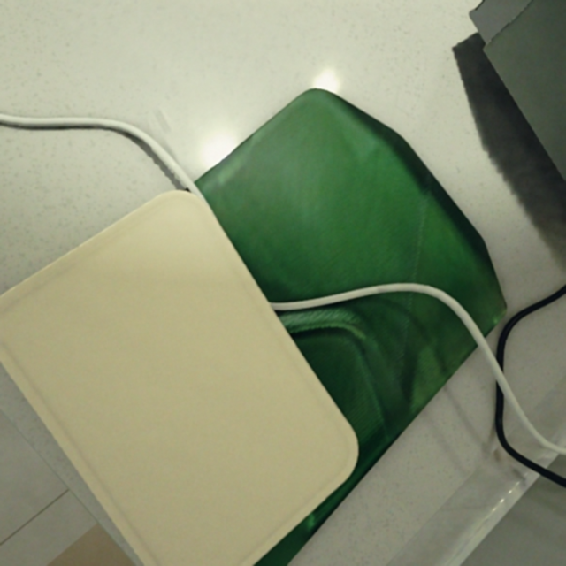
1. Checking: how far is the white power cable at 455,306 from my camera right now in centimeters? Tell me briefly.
Estimated at 28.0 centimeters.
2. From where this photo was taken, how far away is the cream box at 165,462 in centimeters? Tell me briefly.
Depth: 23.4 centimeters.
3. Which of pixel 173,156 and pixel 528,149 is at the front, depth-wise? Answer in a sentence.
Pixel 173,156 is nearer.
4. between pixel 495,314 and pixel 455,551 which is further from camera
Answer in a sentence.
Pixel 495,314 sits farther back.
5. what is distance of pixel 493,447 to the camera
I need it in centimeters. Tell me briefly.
Approximately 35.1 centimeters.
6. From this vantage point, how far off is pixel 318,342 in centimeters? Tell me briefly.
Around 31.1 centimeters.
